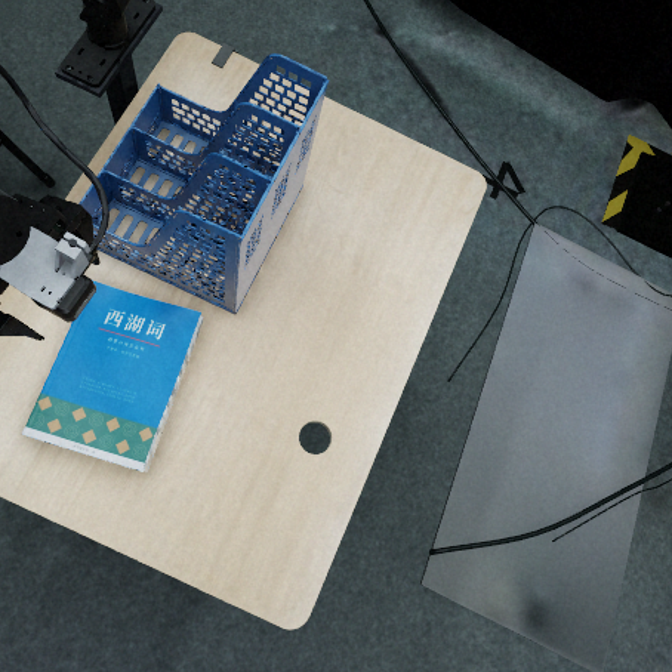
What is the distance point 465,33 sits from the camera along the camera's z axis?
6.426ft

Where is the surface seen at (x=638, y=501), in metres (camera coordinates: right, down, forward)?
(0.753, 0.410, 1.626)

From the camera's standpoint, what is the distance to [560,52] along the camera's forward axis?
1769 millimetres

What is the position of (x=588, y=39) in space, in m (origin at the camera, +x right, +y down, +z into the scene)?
(0.661, -0.777, 1.693)

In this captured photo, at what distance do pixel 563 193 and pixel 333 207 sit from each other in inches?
40.86

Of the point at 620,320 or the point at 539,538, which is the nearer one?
the point at 539,538

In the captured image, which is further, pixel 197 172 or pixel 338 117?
pixel 338 117

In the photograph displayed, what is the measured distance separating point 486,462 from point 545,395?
0.789ft

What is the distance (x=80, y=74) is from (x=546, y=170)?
1.310m

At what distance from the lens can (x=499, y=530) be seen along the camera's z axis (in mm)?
1548

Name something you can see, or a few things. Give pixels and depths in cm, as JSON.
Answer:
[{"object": "book", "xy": [130, 395], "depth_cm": 89.8}, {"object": "blue plastic file rack", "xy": [237, 283], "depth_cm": 86.7}]

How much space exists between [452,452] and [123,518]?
907mm

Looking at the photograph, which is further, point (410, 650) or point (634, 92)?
point (634, 92)

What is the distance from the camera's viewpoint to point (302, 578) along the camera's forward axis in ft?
2.985

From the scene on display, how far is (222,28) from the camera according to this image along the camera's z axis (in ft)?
5.973

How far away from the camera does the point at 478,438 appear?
5.256 ft

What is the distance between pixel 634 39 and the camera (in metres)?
1.627

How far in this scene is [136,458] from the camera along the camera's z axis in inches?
34.37
